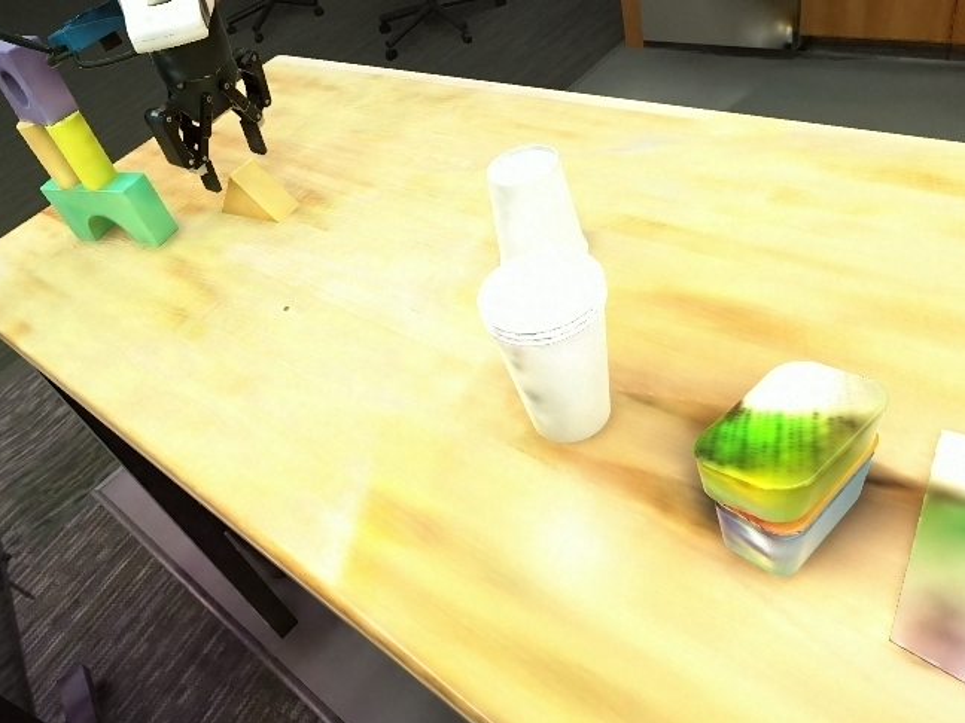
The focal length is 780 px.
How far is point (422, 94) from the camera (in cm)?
97.7
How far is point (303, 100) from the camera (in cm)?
107.1
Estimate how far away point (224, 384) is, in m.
0.686
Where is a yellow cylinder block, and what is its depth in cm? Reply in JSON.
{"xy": [88, 161], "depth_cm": 84.1}
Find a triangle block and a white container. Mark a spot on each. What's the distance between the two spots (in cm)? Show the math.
Triangle block: pixel (276, 206), depth ≈ 85.9 cm
White container: pixel (569, 389), depth ≈ 48.8 cm
Offset in the image plane ≈ 34.5 cm
Depth offset = 85.9 − 48.8 = 37.1 cm
Distance = √(offset in the image plane² + depth offset²) = √(34.5² + 37.1²) = 50.7 cm
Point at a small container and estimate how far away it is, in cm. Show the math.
Pixel: (782, 484)
Edges: (728, 510), (848, 372)
Size in pixels = √((848 − 728)² + (510 − 372)²) = 183 px
Physical size ≈ 9.2 cm
Depth = focal length × physical size / size in pixels = 780 × 9.2 / 183 = 39.2 cm
